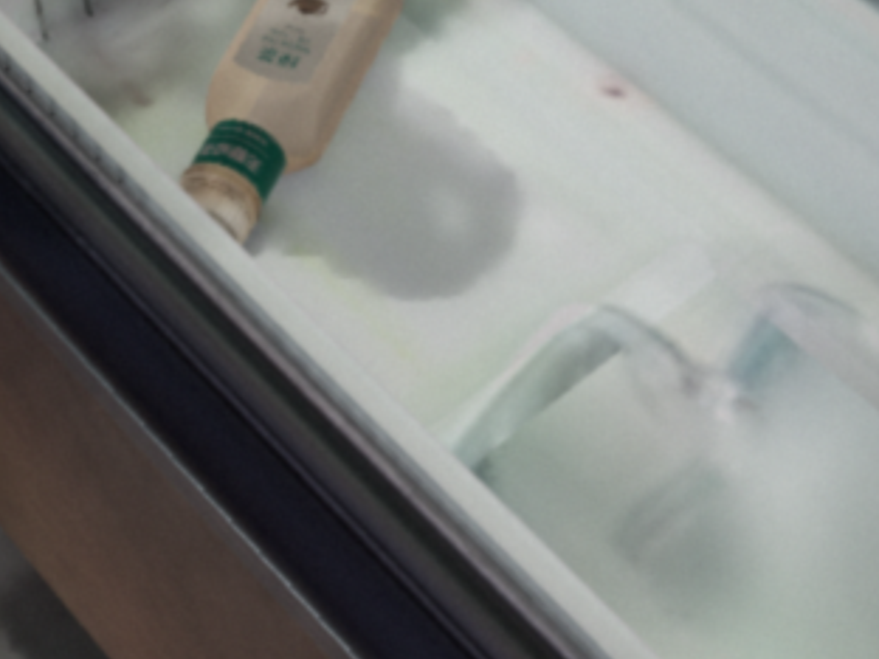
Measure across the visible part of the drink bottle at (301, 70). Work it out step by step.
Real size ~ 6.8 cm
Opposite edges: (237, 35), (352, 98)
Apparent size = sqrt((352 - 237)**2 + (98 - 35)**2) = 131 px
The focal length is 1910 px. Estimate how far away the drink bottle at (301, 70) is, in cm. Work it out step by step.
Distance = focal length * real size / apparent size = 1910 * 6.8 / 131 = 99.1 cm
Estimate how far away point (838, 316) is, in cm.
91.2
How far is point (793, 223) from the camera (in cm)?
94.9
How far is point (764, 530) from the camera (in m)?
0.837
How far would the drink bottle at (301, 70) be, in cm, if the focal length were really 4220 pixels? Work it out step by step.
Distance = focal length * real size / apparent size = 4220 * 6.8 / 131 = 219.1 cm
